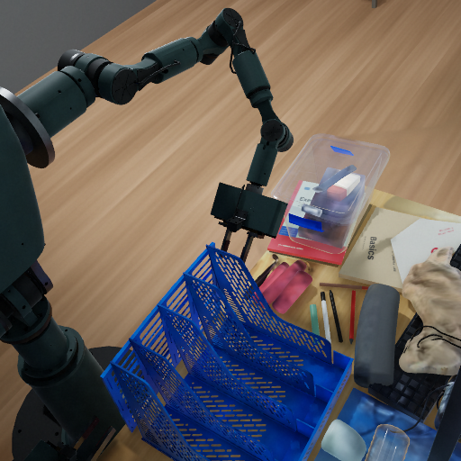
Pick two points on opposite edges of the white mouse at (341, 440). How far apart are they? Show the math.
True size ≈ 7.4 cm
Edges: (326, 432), (364, 454)
Size in pixels = √((364 − 326)² + (454 − 432)²) = 44 px
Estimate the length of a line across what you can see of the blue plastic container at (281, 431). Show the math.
True size ≈ 33.4 cm
Edges: (168, 330), (312, 448)
Size in pixels = √((312 − 168)² + (448 − 330)²) = 186 px
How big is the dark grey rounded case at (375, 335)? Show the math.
True size ≈ 21.8 cm
Edges: (372, 384), (380, 283)
Size in pixels = √((380 − 372)² + (384 − 283)²) = 101 px
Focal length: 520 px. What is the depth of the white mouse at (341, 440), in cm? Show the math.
Depth = focal length × true size / size in pixels = 520 × 7.4 / 44 = 87.5 cm
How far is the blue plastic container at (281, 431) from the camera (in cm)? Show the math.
Depth = focal length × true size / size in pixels = 520 × 33.4 / 186 = 93.4 cm
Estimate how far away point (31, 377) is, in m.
1.184
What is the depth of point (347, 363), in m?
1.042
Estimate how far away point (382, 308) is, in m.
1.069
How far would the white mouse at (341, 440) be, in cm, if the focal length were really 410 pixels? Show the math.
Depth = focal length × true size / size in pixels = 410 × 7.4 / 44 = 69.0 cm
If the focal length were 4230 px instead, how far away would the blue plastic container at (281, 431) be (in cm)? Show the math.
Depth = focal length × true size / size in pixels = 4230 × 33.4 / 186 = 759.6 cm
